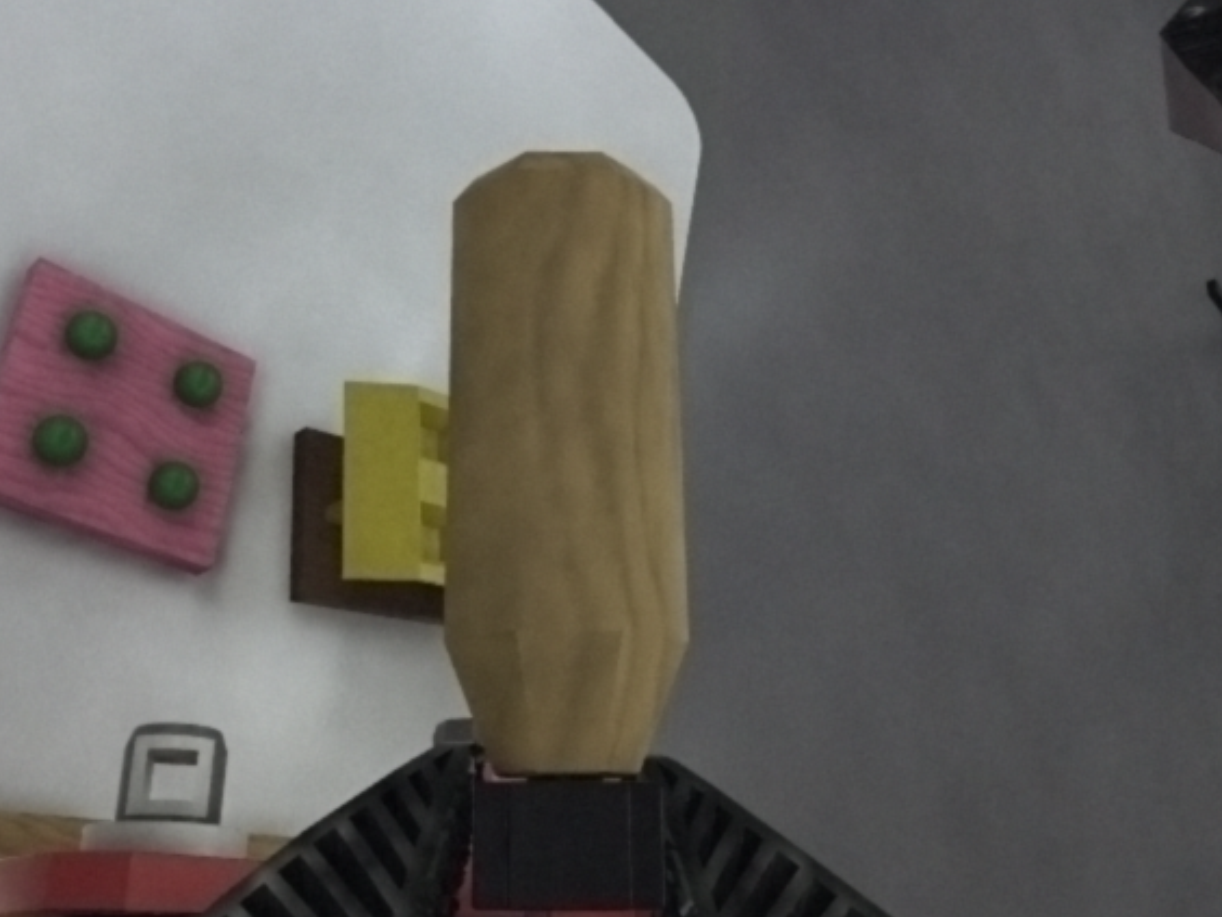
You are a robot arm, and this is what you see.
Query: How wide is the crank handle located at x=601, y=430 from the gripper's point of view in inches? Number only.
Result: 0.7
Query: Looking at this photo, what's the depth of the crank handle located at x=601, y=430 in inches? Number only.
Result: 3.6
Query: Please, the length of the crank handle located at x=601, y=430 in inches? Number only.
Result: 2.3
